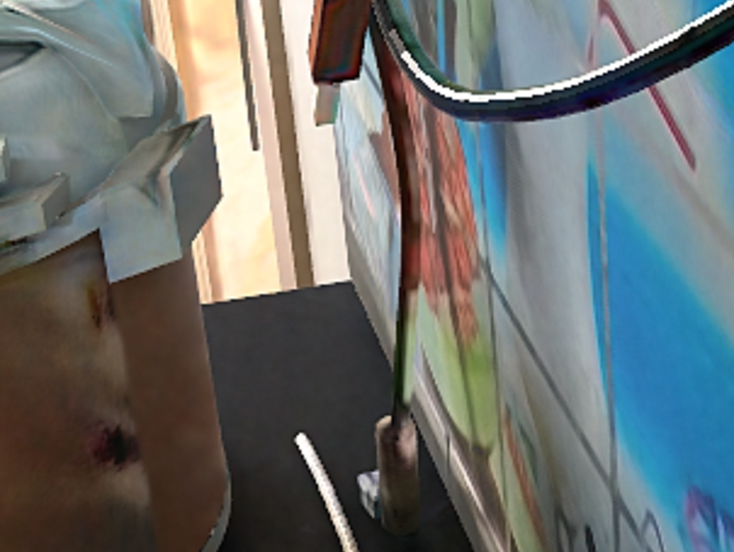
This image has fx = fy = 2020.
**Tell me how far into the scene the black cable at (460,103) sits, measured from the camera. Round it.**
0.41 metres

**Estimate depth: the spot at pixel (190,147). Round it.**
0.81 metres

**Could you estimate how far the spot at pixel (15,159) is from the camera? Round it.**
0.77 metres

